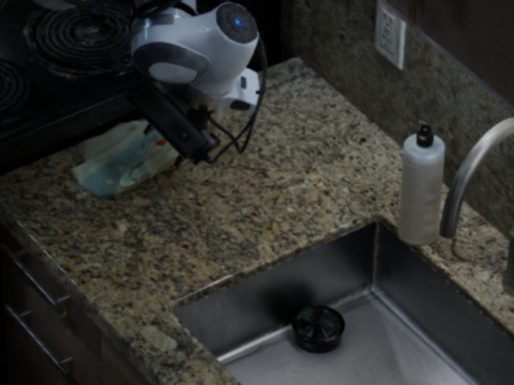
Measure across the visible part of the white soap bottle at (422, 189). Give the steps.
Real span ≈ 6.0 cm
Edge pixels: (400, 188), (440, 191)
Span in the image = √((440 − 400)² + (191 − 188)²) = 40 px
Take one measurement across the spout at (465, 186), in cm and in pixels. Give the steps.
Real span ≈ 18.0 cm
Edge pixels: (439, 233), (503, 121)
Span in the image = √((503 − 439)² + (233 − 121)²) = 129 px
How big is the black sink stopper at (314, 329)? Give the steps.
Real span ≈ 8.0 cm
Edge pixels: (291, 329), (343, 329)
Span in the image = 343 − 291 = 52 px
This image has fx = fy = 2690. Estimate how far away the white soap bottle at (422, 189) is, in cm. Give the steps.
Distance from the camera = focal length × real span ÷ span in the image = 2690 × 6.0 ÷ 40 = 403.5 cm
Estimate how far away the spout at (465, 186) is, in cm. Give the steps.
Distance from the camera = focal length × real span ÷ span in the image = 2690 × 18.0 ÷ 129 = 375.3 cm
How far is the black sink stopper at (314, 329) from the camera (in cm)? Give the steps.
Distance from the camera = focal length × real span ÷ span in the image = 2690 × 8.0 ÷ 52 = 413.8 cm
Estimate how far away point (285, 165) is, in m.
4.227
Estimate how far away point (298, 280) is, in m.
4.122
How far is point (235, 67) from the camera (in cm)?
391.1
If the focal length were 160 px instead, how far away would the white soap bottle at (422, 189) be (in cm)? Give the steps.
Distance from the camera = focal length × real span ÷ span in the image = 160 × 6.0 ÷ 40 = 24.0 cm
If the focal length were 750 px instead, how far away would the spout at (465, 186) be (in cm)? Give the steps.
Distance from the camera = focal length × real span ÷ span in the image = 750 × 18.0 ÷ 129 = 104.7 cm
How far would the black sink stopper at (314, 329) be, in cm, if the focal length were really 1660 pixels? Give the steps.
Distance from the camera = focal length × real span ÷ span in the image = 1660 × 8.0 ÷ 52 = 255.4 cm
